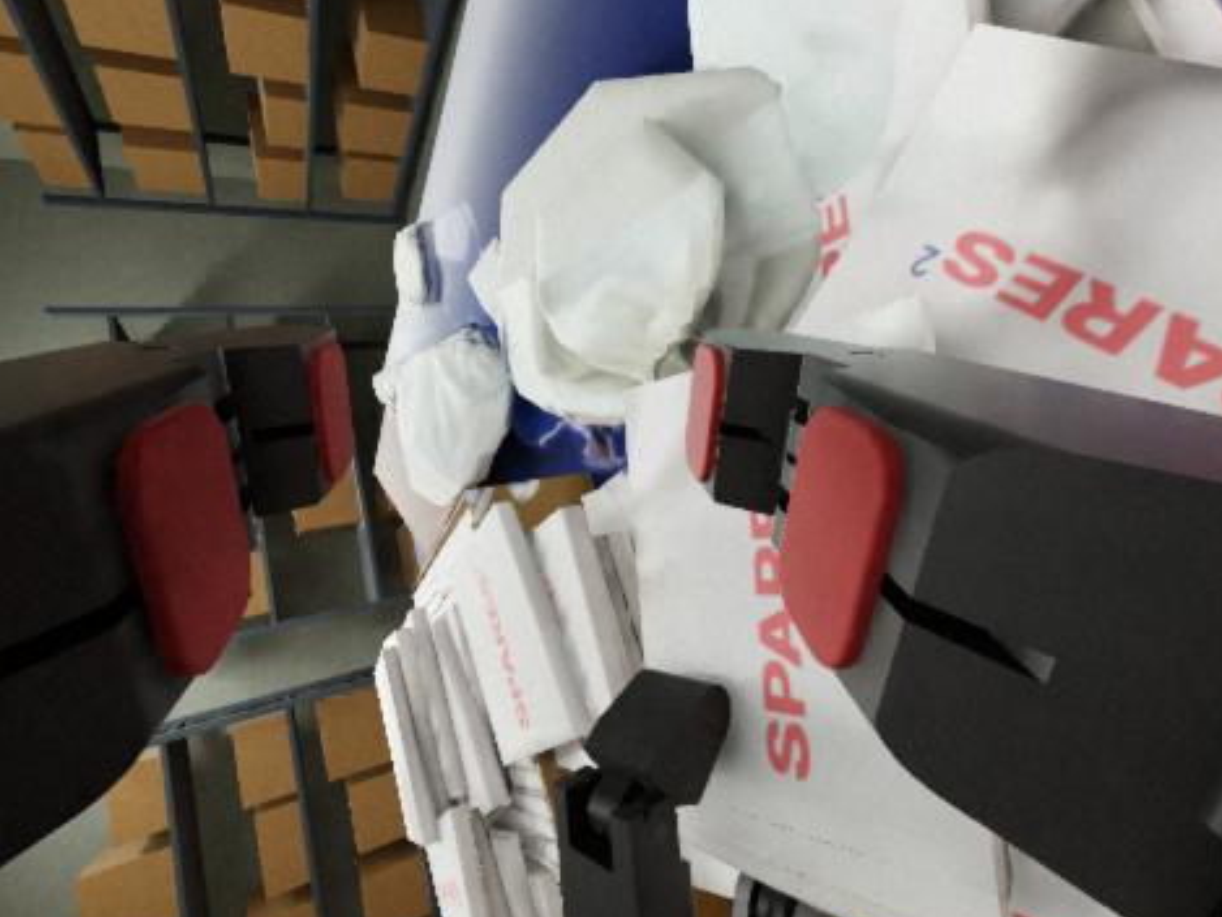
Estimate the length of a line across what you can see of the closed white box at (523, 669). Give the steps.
Real span: about 19.6 cm
Edge pixels: (476, 528), (549, 747)
Span in pixels = sqrt((549 - 476)^2 + (747 - 528)^2) = 231 px
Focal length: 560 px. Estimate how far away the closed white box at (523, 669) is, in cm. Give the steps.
Distance = focal length * real span / span in pixels = 560 * 19.6 / 231 = 47.5 cm
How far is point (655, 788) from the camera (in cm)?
21.4
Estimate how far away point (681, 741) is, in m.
0.221
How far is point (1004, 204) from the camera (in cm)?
20.1
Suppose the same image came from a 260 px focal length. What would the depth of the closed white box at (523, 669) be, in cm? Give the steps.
Distance = focal length * real span / span in pixels = 260 * 19.6 / 231 = 22.1 cm
